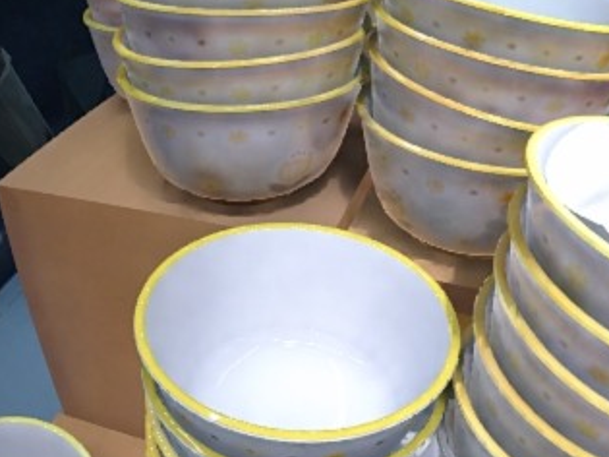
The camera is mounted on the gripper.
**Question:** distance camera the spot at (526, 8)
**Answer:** Looking through the camera, the spot at (526, 8) is about 314 mm away.

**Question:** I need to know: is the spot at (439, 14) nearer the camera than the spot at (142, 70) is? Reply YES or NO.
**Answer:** YES.

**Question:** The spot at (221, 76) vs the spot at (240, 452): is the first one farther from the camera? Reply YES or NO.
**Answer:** YES.

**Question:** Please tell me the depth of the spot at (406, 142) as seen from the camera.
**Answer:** From the lens, the spot at (406, 142) is about 267 mm away.

